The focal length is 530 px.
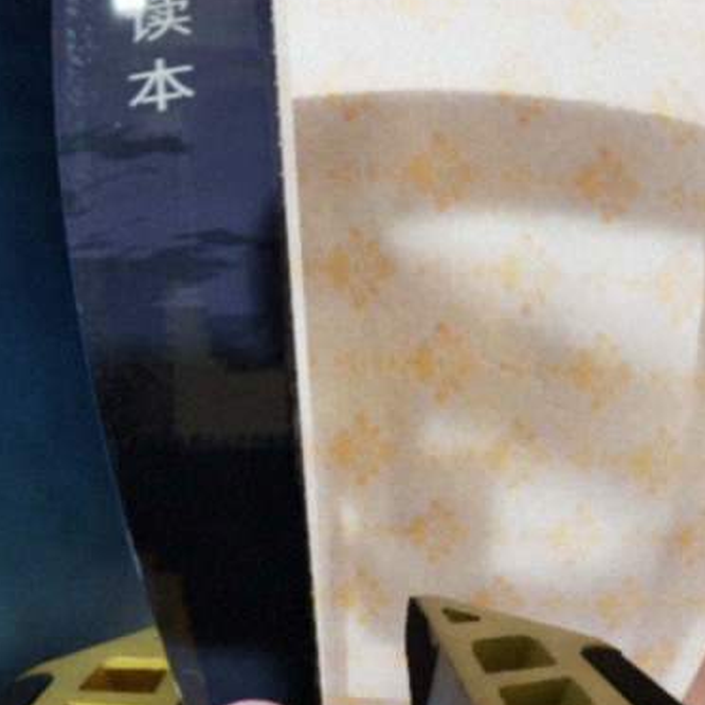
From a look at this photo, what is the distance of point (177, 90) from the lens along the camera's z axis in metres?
0.031

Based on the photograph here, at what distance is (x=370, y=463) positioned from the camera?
409mm

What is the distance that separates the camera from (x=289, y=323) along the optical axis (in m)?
0.036

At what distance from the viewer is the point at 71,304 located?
8.0cm

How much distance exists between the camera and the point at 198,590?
40 mm

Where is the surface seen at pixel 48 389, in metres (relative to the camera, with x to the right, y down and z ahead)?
(-0.047, 0.004, 0.073)

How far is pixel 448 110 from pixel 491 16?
90mm

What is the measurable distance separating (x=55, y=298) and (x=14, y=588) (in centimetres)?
4.6

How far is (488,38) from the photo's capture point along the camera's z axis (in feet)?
1.127

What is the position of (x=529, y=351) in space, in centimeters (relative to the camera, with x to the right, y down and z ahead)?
(13.1, -0.5, 38.0)

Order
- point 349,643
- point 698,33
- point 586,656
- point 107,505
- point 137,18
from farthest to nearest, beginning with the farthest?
point 349,643 → point 698,33 → point 107,505 → point 586,656 → point 137,18

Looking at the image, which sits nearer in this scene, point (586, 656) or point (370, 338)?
point (586, 656)

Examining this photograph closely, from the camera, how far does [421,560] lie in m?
0.419

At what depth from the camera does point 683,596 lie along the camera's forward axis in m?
0.395

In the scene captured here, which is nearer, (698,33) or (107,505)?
(107,505)

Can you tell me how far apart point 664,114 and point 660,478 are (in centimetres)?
29.2

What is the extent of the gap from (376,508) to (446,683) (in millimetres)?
365
